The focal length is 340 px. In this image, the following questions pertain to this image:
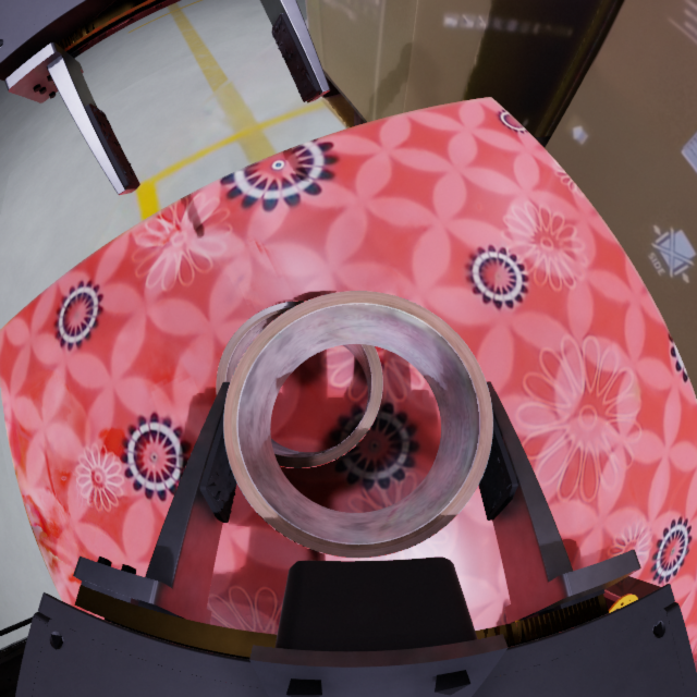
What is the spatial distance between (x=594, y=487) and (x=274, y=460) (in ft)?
0.744

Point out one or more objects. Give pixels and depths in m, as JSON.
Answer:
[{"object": "beige tape roll", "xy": [466, 416], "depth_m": 0.114}]

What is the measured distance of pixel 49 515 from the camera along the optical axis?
19.2cm

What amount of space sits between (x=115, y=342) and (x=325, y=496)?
196 mm

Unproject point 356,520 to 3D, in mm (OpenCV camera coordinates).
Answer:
(3, 67, 124)

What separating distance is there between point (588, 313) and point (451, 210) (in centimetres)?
13.9

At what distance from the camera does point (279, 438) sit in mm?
211

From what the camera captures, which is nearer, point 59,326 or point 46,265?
point 59,326

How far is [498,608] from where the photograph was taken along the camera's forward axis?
176 millimetres

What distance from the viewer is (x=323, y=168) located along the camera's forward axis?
264mm

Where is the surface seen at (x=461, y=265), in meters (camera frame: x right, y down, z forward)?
(0.083, -0.061, 0.239)

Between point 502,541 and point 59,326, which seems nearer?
point 502,541

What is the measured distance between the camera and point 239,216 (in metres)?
0.253

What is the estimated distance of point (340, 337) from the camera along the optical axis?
145 mm

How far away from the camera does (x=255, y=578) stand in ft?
0.612

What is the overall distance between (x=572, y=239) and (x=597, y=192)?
0.389 meters

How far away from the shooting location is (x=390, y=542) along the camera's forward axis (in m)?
0.092

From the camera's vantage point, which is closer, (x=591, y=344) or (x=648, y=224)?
(x=591, y=344)
